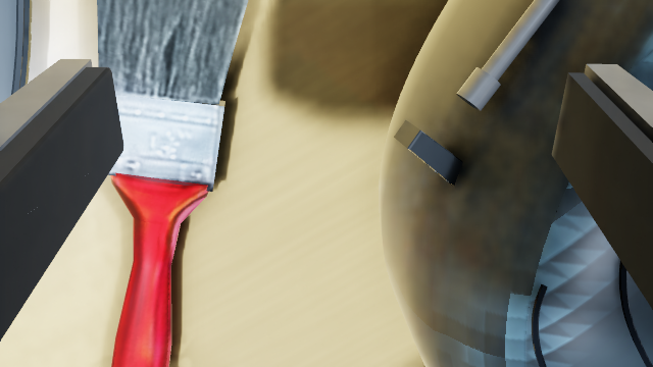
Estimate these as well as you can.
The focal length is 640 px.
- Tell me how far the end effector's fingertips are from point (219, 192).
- 0.151 metres
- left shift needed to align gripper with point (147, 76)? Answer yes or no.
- yes
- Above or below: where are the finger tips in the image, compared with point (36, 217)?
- above
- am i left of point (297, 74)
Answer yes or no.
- no
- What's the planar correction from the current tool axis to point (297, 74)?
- 0.013 metres to the left and 0.043 metres down
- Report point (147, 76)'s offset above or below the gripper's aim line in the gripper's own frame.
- 0.037 metres down
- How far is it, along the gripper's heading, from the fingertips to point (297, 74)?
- 0.133 metres
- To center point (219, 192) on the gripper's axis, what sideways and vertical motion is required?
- 0.042 metres to the left and 0.083 metres down
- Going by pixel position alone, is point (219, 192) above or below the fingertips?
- below
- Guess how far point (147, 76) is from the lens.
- 0.205 metres
